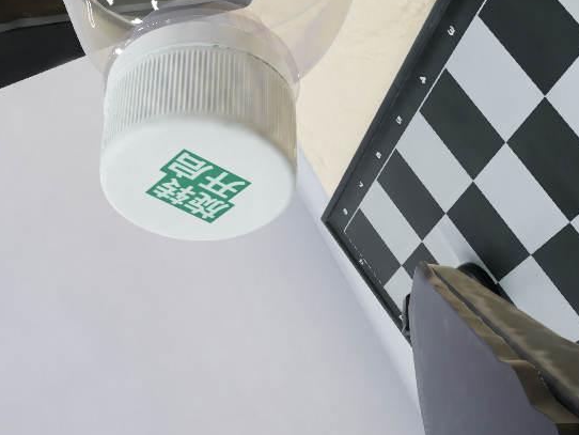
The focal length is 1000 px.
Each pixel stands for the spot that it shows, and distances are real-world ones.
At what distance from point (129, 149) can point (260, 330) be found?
48.9 centimetres

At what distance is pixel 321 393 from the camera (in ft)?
2.078

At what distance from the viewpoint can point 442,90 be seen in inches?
14.98

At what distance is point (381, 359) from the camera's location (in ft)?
2.130

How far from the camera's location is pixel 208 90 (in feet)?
0.460

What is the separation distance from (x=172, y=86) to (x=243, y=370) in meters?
0.490

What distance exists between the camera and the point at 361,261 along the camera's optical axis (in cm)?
53.5

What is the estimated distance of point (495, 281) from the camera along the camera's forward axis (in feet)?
1.387

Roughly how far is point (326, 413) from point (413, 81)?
29.7 cm

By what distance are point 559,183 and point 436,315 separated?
0.228 meters

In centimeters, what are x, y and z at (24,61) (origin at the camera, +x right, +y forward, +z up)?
(-5.6, 20.4, 3.3)

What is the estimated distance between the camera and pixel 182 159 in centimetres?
14.3

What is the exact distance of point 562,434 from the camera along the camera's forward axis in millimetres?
90

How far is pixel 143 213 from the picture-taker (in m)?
0.153

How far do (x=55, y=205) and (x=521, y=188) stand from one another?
31.1 cm

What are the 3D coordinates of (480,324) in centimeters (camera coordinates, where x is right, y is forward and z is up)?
(2.2, 11.8, -1.2)

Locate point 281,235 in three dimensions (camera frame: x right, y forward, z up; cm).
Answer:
(-0.5, 63.3, -1.1)
